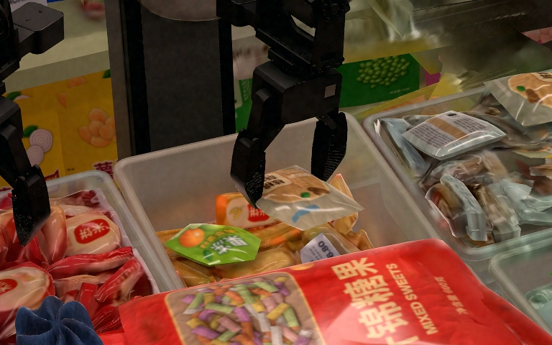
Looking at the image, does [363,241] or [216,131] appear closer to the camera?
[363,241]

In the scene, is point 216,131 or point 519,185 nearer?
point 519,185

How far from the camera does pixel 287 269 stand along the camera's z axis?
6.738ft

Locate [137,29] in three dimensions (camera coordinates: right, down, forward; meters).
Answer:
(-0.177, -0.184, 2.545)

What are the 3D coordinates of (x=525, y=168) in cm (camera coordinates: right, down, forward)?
(28.3, -0.4, 225.4)

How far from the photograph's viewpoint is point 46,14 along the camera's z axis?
1.984 m

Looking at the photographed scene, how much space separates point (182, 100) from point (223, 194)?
0.302 meters

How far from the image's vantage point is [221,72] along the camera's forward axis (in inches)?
103.70

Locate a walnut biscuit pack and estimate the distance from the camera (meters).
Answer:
[307,195], 2.138 meters

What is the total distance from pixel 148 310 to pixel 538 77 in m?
0.625

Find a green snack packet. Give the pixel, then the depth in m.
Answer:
(223, 246), 2.291 m

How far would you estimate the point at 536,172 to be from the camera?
2.248 metres

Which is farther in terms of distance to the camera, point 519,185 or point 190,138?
point 190,138

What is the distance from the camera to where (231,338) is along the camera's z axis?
1929mm

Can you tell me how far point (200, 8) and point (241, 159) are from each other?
10.04 inches

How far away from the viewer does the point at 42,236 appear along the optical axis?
2.183 meters

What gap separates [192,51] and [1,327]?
2.137 feet

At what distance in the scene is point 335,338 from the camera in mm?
1949

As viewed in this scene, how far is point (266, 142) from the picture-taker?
2097 millimetres
